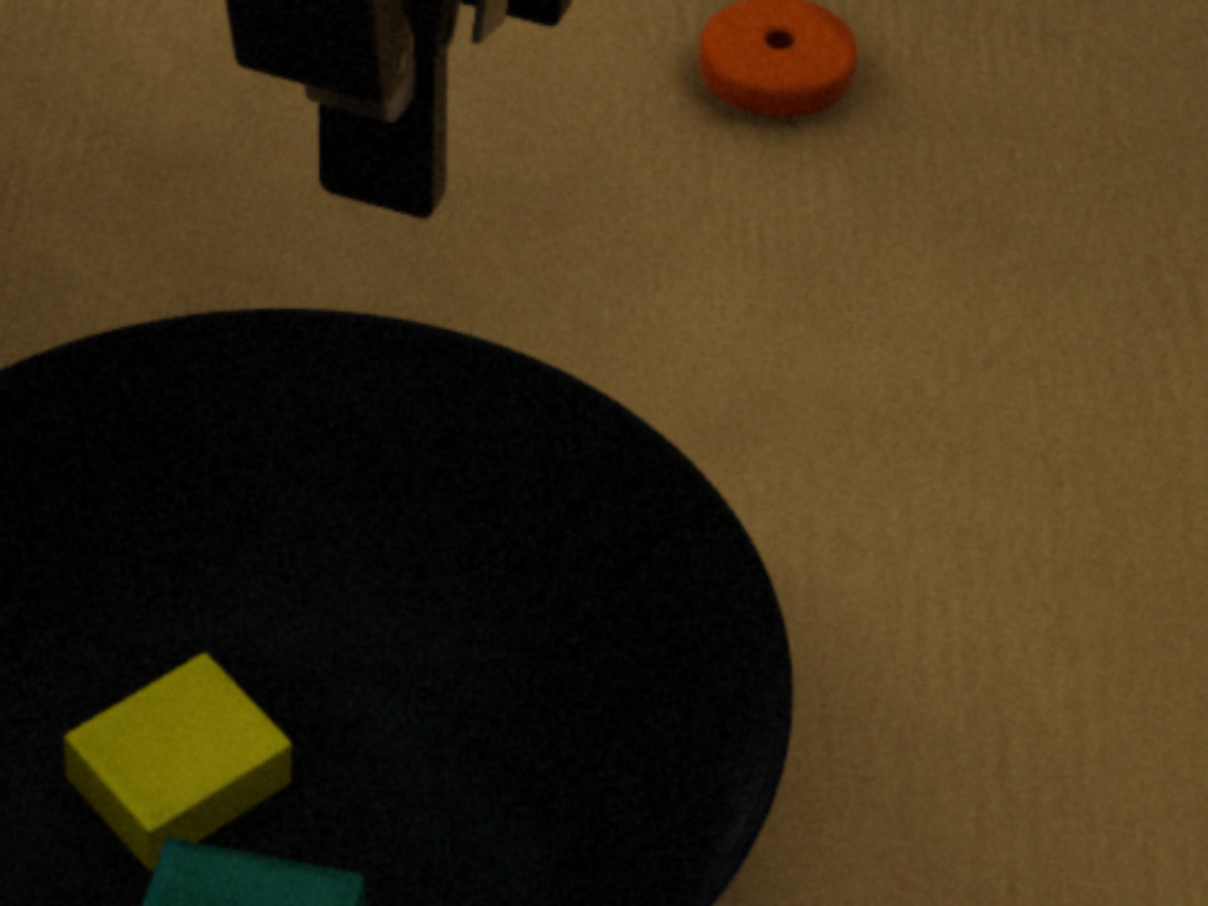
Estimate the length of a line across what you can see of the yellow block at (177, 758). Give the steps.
Actual size ≈ 3.4 cm
Endpoints: (95, 811), (257, 709)
Size in the image = √((257 − 95)² + (811 − 709)²) = 191 px
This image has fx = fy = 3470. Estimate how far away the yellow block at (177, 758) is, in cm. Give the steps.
Distance = focal length × actual size / size in the image = 3470 × 3.4 / 191 = 61.8 cm
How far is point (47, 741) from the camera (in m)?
0.63
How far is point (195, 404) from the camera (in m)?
0.64
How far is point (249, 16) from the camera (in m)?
0.56
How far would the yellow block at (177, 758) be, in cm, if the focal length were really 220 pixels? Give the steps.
Distance = focal length × actual size / size in the image = 220 × 3.4 / 191 = 3.9 cm
